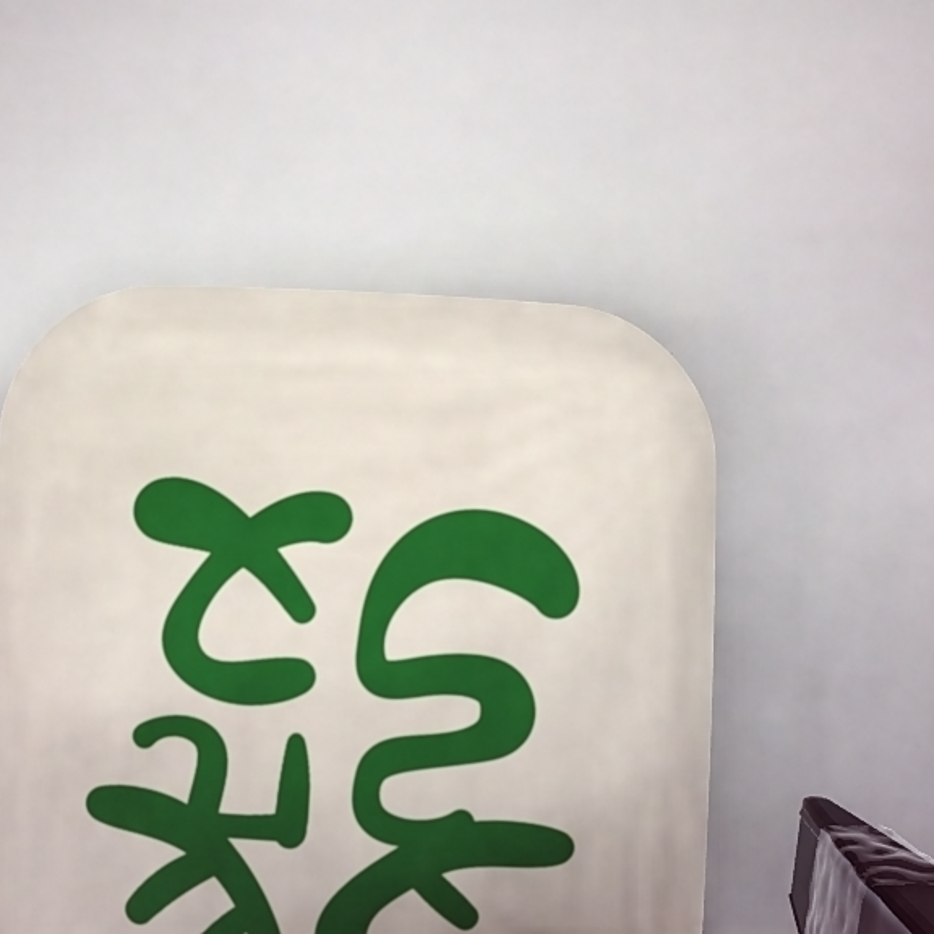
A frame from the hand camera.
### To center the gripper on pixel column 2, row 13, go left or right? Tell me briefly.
Left for pixel column 2, row 13.

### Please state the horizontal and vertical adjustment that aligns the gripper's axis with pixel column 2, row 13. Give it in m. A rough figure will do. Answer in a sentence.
The sideways and vertical offset from the gripper's axis to pixel column 2, row 13 is 0.06 metres left and 0.07 metres up.

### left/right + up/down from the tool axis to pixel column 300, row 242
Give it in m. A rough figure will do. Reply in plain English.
Needs 0.01 metres left and 0.03 metres up to point at pixel column 300, row 242.

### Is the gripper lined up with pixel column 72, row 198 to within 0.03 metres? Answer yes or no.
no

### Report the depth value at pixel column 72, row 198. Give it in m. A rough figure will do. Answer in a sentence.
The depth is 0.21 metres.

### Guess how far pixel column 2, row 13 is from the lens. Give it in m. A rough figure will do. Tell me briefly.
Estimated at 0.21 metres.

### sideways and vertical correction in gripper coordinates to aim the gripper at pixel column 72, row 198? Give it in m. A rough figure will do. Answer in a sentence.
The alignment correction needed for pixel column 72, row 198 in the end effector's frame is 0.04 metres left and 0.04 metres up.

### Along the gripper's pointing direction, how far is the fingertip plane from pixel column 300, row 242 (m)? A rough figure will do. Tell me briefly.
Around 0.11 metres forward.

